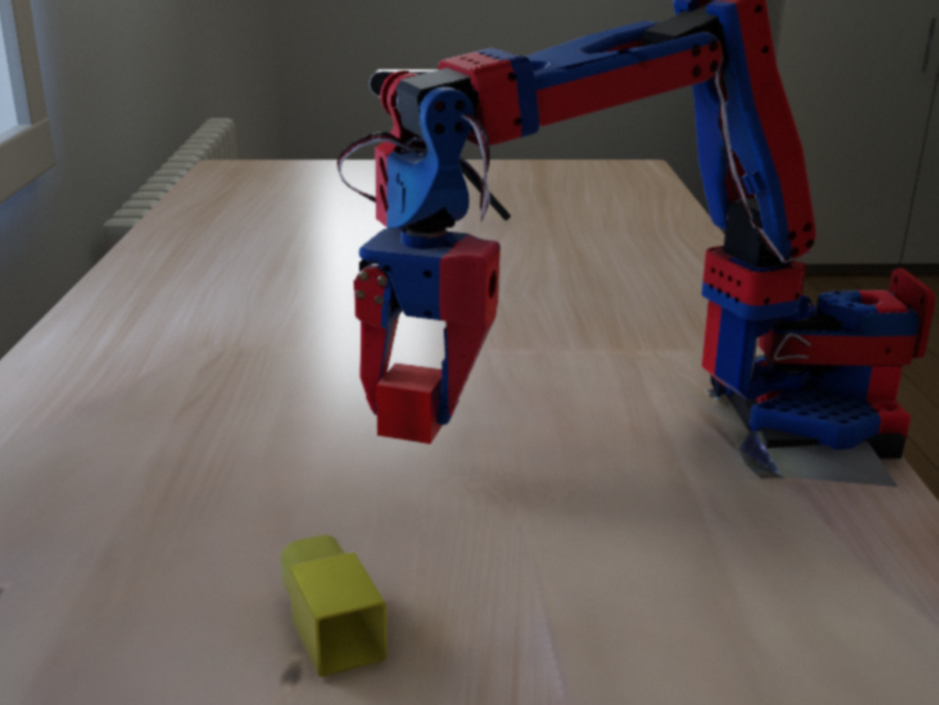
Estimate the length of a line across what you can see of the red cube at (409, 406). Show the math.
Actual size ≈ 4.2 cm
Endpoints: (409, 365), (409, 440)
Size in the image = 440 - 365 = 75 px
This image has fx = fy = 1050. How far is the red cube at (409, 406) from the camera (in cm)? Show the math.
Depth = focal length · actual size / size in the image = 1050 · 4.2 / 75 = 58.8 cm
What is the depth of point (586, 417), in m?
0.662
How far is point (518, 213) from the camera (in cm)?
109.7
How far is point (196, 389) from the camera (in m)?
0.706
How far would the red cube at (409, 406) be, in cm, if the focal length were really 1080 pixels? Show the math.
Depth = focal length · actual size / size in the image = 1080 · 4.2 / 75 = 60.5 cm
